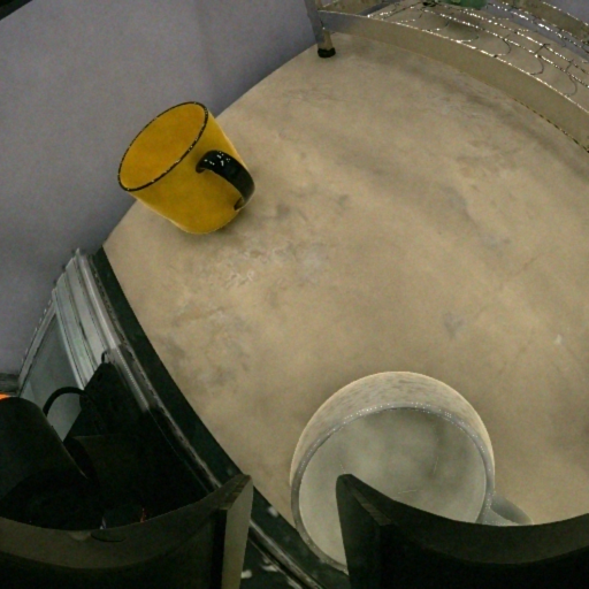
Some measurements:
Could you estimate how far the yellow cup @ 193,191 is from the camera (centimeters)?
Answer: 18.9 centimeters.
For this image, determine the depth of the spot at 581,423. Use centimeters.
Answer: The camera is 11.6 centimeters from the spot at 581,423.
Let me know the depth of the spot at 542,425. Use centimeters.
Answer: Looks like 12.9 centimeters.
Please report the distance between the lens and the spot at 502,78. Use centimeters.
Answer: Roughly 13.8 centimeters.
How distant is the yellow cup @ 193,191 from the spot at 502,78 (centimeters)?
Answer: They're about 25.9 centimeters apart.
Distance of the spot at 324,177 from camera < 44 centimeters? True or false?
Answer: True.
